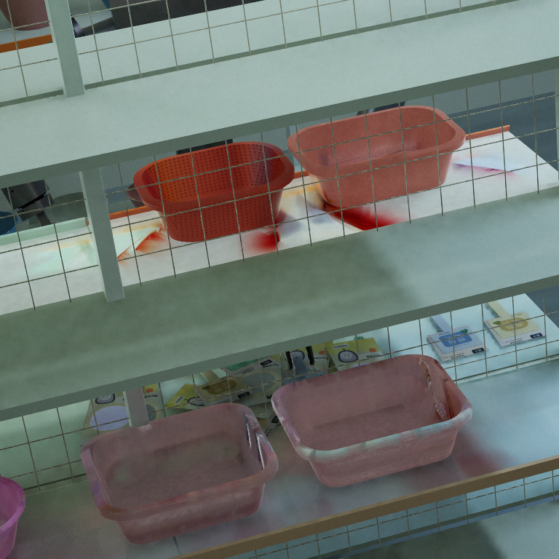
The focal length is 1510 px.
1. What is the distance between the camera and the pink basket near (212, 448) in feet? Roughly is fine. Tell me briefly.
Looks like 9 feet.
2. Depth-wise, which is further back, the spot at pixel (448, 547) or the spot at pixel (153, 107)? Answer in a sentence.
The spot at pixel (448, 547) is more distant.
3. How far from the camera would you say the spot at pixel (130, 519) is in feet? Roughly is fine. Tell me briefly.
Somewhere near 8 feet.
